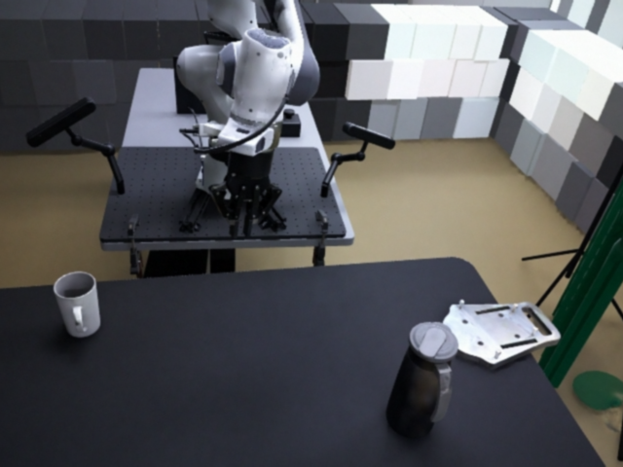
please estimate depth for the flask @ [405, 413]
Tell me briefly.

Depth: 3.5 ft.

How much distance separates the camera from the white mug @ [77, 306]? Tell me briefly.

Around 3.9 ft.

Of the two, the point at [181, 232] and the point at [171, 134], which is closest to the camera? Tell me briefly.

The point at [181, 232], it seems.

In this picture, how far from the camera is the metal mounting plate @ [505, 341]? Tell me briefly.

Depth: 4.3 ft.

need distance the metal mounting plate @ [505, 341] to the white mug @ [77, 306]
Tell me briefly.

Looks like 3.1 ft.

Where along the depth axis is the point at [211, 386], counting from the camera? Answer in a sentence.

I'd estimate 3.8 ft.

What's the range from the camera to the point at [343, 366]? Answer in a sentence.

I'd estimate 4.1 ft.

Which is the more distant of the point at [73, 135] and the point at [450, 449]? Answer in a sentence.

The point at [73, 135] is more distant.

